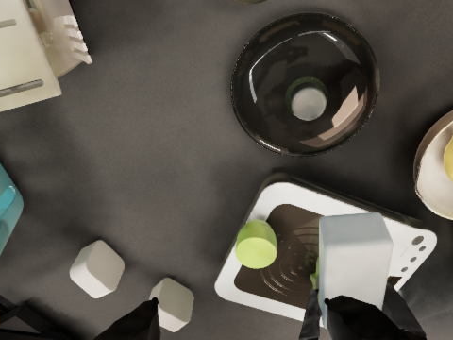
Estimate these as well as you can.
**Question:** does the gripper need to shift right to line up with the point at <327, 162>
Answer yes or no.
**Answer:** Yes

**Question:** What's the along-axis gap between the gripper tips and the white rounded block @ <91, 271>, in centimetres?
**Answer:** 19.5 centimetres

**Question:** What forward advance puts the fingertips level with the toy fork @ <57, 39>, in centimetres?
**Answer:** 12.3 centimetres

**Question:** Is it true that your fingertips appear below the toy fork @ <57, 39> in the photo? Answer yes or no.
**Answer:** Yes

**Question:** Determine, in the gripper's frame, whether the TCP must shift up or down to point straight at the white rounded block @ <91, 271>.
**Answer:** Down

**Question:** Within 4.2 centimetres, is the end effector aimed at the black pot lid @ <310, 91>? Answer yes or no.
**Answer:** No

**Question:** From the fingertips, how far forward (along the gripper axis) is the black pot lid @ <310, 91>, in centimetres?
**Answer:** 17.0 centimetres

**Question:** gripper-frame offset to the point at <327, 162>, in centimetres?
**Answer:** Right 6.7 centimetres, down 2.1 centimetres, forward 21.9 centimetres

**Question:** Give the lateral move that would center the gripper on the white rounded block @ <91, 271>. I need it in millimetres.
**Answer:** Left 148 millimetres

